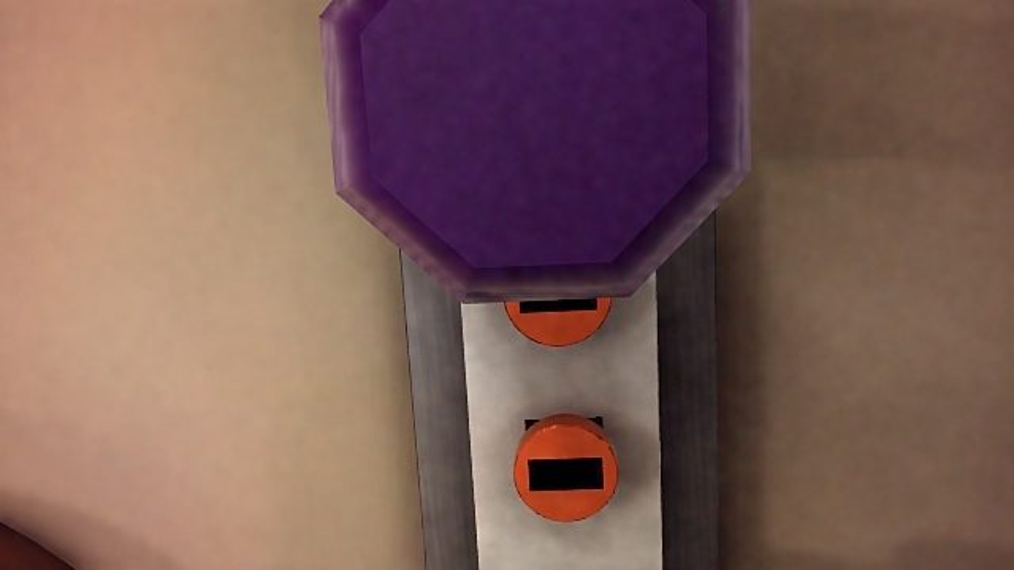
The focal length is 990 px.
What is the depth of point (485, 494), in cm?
17.0
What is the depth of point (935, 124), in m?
0.174
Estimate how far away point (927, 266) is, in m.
0.180
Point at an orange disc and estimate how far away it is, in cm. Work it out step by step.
Pixel: (564, 491)
Edges: (565, 413), (565, 522)
Apparent size = 522 - 413 = 109 px
Real size ≈ 1.8 cm
Depth = focal length · real size / apparent size = 990 · 1.8 / 109 = 16.3 cm
